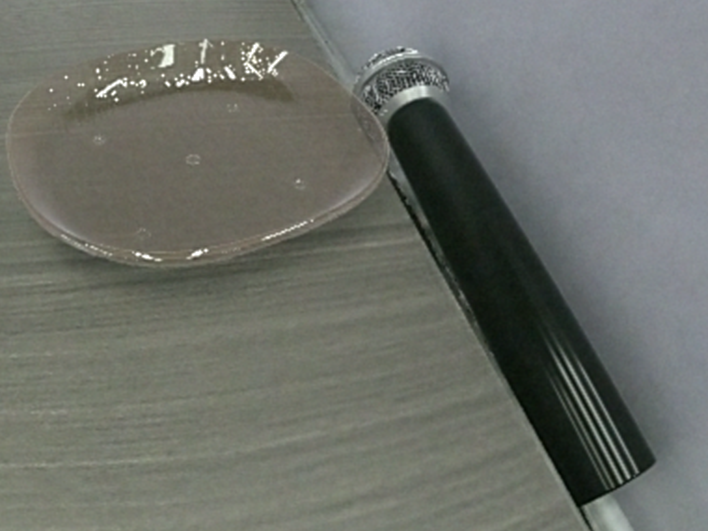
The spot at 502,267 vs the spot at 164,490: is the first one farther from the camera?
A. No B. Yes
B
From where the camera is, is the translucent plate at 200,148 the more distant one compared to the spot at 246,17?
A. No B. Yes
A
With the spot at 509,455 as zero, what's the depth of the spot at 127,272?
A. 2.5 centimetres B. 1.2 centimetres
A
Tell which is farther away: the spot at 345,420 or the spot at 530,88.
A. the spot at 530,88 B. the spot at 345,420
A
